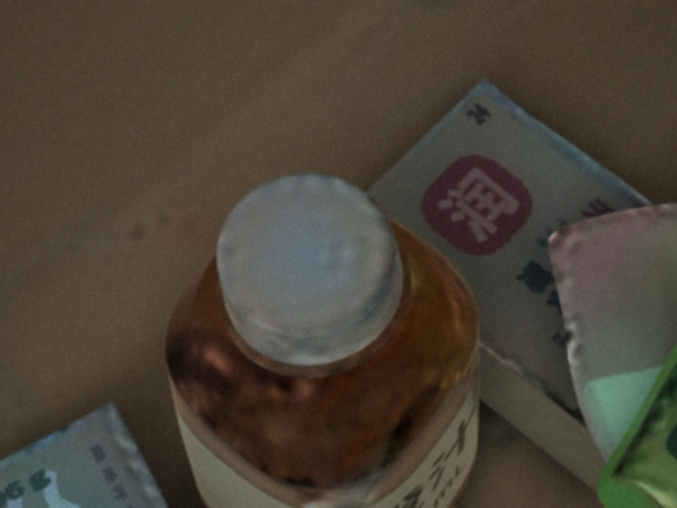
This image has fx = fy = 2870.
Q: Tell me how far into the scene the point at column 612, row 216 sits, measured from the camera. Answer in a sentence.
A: The image puts the point at column 612, row 216 at a depth of 70.5 cm.
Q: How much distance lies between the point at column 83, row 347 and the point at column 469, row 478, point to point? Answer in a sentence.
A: The real-world distance between the point at column 83, row 347 and the point at column 469, row 478 is approximately 11.1 cm.
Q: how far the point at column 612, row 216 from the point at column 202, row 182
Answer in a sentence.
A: The straight-line distance between the point at column 612, row 216 and the point at column 202, row 182 is 14.0 cm.
